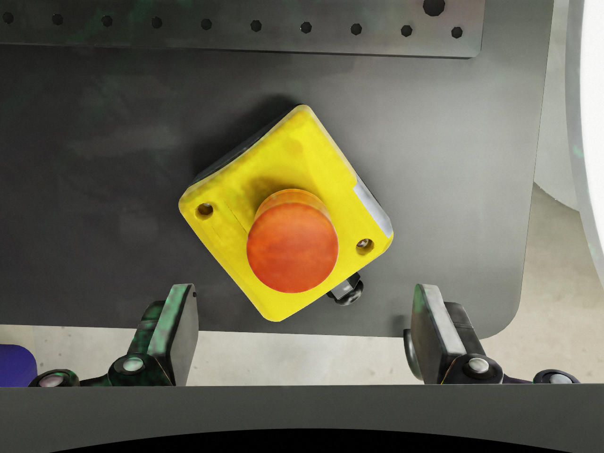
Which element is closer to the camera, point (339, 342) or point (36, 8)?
point (36, 8)

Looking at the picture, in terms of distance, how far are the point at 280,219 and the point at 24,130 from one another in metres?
0.182

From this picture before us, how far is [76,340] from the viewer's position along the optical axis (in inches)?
46.74

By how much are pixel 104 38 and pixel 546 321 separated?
109.1cm

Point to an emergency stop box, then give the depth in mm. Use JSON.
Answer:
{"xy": [272, 223], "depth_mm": 223}

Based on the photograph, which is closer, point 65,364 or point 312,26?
point 312,26

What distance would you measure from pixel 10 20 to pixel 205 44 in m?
0.101

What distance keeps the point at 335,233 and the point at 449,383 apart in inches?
3.83

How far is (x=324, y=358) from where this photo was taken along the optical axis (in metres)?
1.190

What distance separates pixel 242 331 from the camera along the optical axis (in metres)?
0.346

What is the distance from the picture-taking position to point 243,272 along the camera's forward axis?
0.900ft

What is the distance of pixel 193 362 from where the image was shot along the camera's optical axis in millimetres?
1195

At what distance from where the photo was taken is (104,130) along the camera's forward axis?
0.320m

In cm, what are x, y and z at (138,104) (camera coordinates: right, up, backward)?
(-8.9, 6.6, -31.6)

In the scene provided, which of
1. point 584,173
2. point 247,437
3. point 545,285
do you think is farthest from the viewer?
point 545,285

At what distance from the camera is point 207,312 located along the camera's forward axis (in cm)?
34.3

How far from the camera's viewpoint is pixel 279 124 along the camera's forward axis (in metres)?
0.271

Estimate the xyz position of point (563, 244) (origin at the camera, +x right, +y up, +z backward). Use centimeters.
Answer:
(50.9, -3.5, -113.2)
